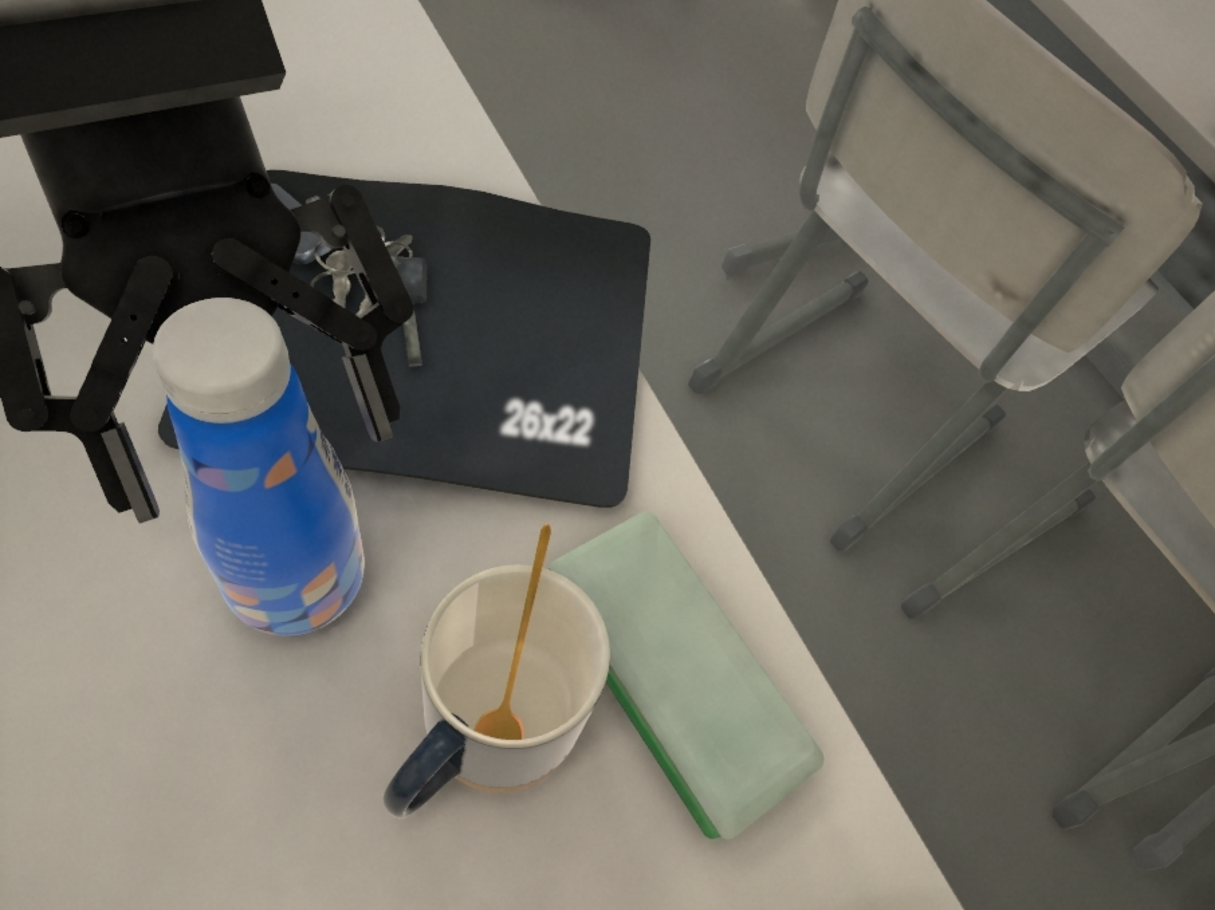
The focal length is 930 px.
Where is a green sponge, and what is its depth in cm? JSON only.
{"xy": [671, 702], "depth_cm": 46.3}
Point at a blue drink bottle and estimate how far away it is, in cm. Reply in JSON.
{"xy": [267, 554], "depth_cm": 38.7}
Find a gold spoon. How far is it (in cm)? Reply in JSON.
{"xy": [498, 727], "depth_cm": 45.2}
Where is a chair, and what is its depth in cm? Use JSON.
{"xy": [1013, 279], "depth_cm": 102.7}
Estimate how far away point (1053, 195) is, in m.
0.90
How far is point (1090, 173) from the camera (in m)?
0.88
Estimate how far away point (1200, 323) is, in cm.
92.2
